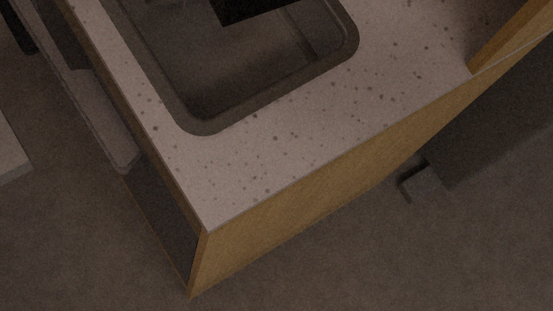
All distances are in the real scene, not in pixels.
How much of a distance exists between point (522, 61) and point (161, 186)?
0.47 meters

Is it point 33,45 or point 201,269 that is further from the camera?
point 33,45

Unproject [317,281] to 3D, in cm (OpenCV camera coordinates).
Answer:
(6.9, 20.8, 119.3)

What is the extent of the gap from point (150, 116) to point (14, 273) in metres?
0.65

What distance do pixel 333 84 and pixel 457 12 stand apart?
14.3 centimetres

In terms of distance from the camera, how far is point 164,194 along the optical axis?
2.405 feet

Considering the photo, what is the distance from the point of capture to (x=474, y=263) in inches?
48.89

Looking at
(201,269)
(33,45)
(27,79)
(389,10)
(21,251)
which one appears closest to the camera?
(389,10)

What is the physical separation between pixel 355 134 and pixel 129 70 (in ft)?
0.66

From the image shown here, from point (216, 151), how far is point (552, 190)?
89.3cm

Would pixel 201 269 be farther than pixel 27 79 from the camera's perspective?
No

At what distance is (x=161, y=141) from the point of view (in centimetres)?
59.6

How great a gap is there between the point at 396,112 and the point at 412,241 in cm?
64.3

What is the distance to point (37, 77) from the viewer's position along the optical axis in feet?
4.01

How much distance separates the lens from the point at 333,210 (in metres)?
1.22

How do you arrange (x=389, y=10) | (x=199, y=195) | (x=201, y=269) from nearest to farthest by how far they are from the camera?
(x=199, y=195) → (x=389, y=10) → (x=201, y=269)

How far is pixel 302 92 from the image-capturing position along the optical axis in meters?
0.63

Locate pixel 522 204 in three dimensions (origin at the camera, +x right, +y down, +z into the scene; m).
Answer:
(0.437, 0.087, 1.286)

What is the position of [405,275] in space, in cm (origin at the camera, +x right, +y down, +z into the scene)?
(21.8, 20.3, 121.8)

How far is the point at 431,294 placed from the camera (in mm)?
1215

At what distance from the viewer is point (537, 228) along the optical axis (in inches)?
50.30

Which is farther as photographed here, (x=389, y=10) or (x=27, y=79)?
(x=27, y=79)

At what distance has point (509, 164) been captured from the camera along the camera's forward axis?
1305 millimetres
